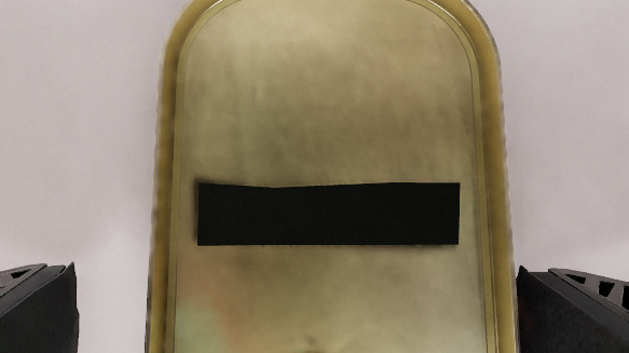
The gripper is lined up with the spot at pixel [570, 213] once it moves 7.5 centimeters to the right and 1.1 centimeters up.
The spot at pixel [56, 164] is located 8.1 centimeters from the end effector's fingertips.
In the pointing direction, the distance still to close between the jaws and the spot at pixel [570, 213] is 3.5 centimeters.
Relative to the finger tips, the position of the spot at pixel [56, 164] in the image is higher.
